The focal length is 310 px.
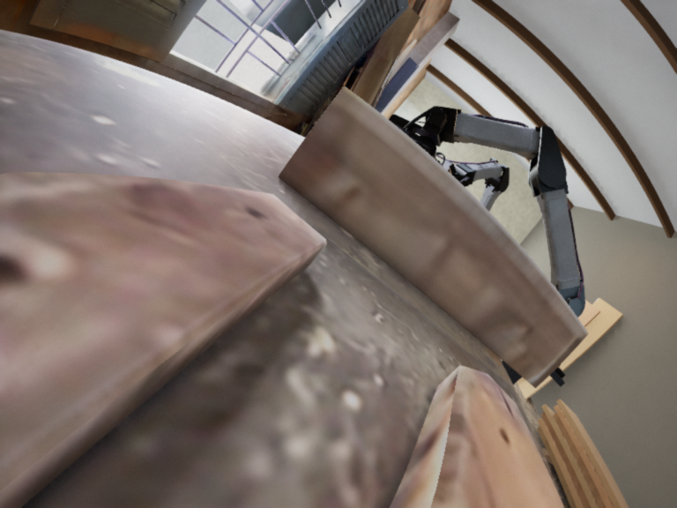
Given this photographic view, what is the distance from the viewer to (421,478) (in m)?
0.06

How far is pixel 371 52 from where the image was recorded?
188.4cm

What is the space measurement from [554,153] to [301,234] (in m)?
0.59

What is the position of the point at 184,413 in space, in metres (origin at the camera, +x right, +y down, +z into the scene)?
(-0.028, 0.029, 0.046)

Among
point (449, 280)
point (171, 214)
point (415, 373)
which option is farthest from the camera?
point (449, 280)

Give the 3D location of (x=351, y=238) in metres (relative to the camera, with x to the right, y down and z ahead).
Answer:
(0.010, -0.012, 0.231)

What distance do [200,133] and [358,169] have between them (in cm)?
11.8

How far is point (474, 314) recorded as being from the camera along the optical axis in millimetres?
244

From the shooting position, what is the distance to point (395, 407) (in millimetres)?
91

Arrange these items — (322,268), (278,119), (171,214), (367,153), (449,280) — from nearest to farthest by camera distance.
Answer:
1. (171,214)
2. (322,268)
3. (367,153)
4. (449,280)
5. (278,119)

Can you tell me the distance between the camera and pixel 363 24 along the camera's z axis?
1.55 m

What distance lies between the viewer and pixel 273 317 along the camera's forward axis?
0.09 meters

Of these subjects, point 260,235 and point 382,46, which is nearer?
point 260,235

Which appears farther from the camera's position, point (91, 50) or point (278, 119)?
point (278, 119)

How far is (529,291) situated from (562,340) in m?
0.08

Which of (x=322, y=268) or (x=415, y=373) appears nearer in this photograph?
(x=415, y=373)

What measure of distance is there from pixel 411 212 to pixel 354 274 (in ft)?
0.28

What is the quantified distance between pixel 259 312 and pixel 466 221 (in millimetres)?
189

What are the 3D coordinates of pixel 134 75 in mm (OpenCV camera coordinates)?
(-183, -160, 199)

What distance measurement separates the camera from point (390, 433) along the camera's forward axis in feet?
0.26

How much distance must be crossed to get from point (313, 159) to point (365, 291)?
11.4 centimetres

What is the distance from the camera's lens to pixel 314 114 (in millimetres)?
2000

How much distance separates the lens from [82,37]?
1.277 ft
